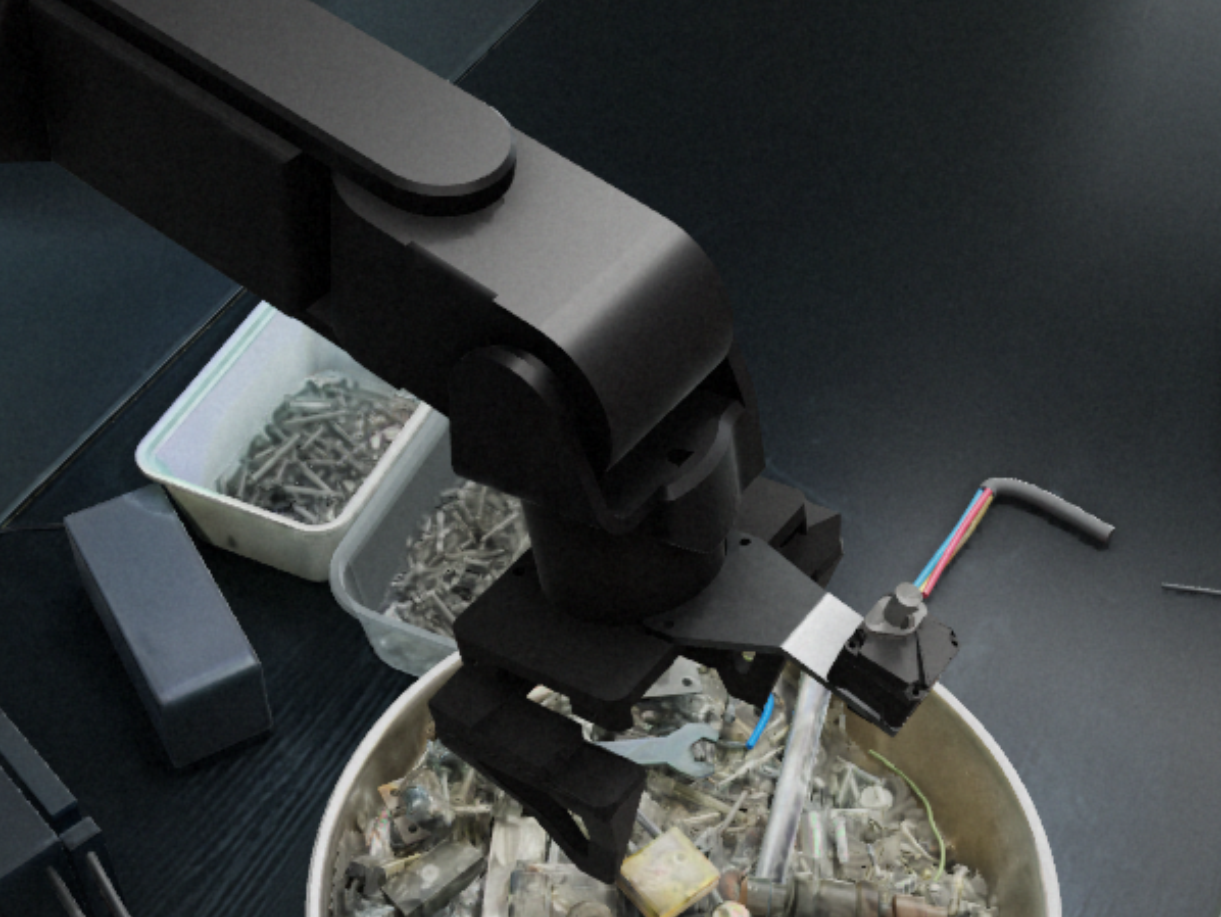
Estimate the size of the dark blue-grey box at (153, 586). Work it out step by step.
Physical span: about 13.4 cm
Edge pixels: (110, 500), (232, 745)
Span in the image = sqrt((232 - 110)^2 + (745 - 500)^2) = 274 px
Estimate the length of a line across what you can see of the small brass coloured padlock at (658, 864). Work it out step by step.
Physical span: about 3.2 cm
Edge pixels: (625, 894), (687, 838)
Span in the image = sqrt((687 - 625)^2 + (894 - 838)^2) = 84 px
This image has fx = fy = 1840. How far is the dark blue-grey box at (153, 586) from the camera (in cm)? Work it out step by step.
Distance from the camera = focal length * physical span / span in the image = 1840 * 13.4 / 274 = 90.0 cm
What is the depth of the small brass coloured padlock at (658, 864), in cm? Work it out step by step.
Distance from the camera = focal length * physical span / span in the image = 1840 * 3.2 / 84 = 70.1 cm
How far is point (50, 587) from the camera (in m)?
0.906
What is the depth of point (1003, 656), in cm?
88.1
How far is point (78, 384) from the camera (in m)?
1.003
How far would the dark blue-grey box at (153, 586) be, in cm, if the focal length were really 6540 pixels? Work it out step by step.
Distance from the camera = focal length * physical span / span in the image = 6540 * 13.4 / 274 = 319.8 cm
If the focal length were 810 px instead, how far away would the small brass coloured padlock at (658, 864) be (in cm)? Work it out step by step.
Distance from the camera = focal length * physical span / span in the image = 810 * 3.2 / 84 = 30.9 cm
